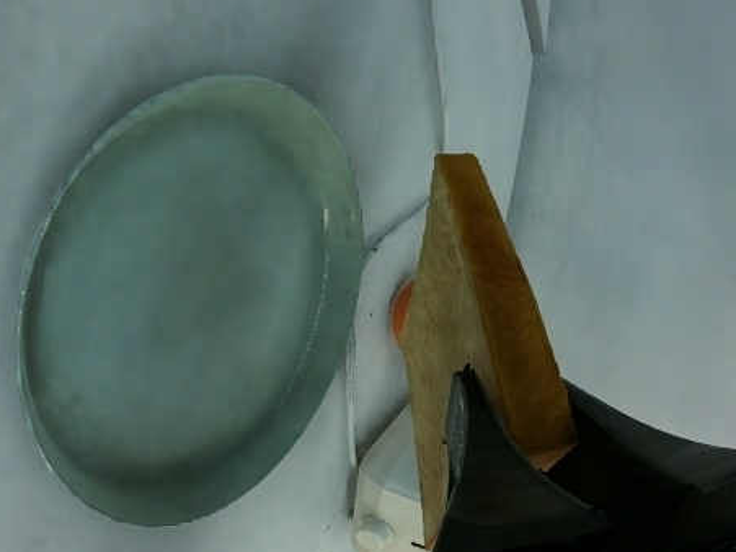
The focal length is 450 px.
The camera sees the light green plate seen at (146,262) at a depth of 141 millimeters.
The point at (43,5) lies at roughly 87 millimeters from the camera.
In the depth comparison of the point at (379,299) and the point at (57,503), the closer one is the point at (57,503).
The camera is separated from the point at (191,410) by 176 millimeters.
